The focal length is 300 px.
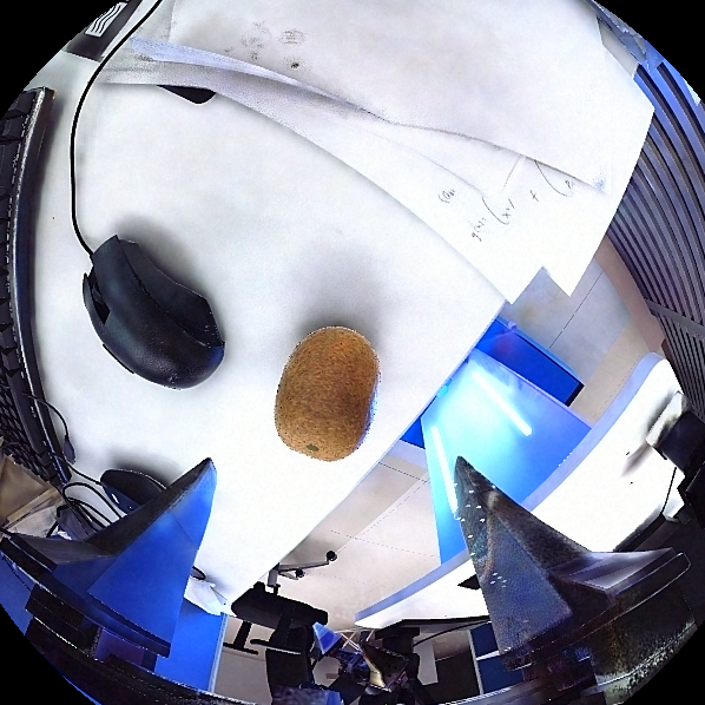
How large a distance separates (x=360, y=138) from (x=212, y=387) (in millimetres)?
180

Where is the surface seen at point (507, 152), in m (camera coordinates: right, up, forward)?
(0.088, 0.115, 0.127)

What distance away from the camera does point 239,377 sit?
0.615 feet

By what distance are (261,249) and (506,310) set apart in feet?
3.19

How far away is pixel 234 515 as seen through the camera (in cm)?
25.3

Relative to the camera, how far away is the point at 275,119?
0.12 meters

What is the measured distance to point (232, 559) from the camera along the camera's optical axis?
29.9cm

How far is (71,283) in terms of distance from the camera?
6.04 inches

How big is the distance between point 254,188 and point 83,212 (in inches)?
5.44

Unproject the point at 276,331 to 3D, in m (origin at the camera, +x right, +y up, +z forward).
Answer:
(-0.046, 0.013, 0.175)

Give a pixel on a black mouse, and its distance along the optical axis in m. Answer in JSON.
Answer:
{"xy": [132, 291], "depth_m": 0.129}

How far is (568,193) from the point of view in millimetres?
134

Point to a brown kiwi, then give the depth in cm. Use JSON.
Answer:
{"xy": [324, 367], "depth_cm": 12.9}

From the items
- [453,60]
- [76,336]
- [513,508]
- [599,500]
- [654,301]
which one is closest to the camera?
[513,508]

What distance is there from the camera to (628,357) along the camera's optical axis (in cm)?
101.1

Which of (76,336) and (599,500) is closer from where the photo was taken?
(76,336)

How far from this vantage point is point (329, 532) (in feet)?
4.71

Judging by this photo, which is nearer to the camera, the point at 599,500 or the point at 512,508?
the point at 512,508

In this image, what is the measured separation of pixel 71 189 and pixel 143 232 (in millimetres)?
84
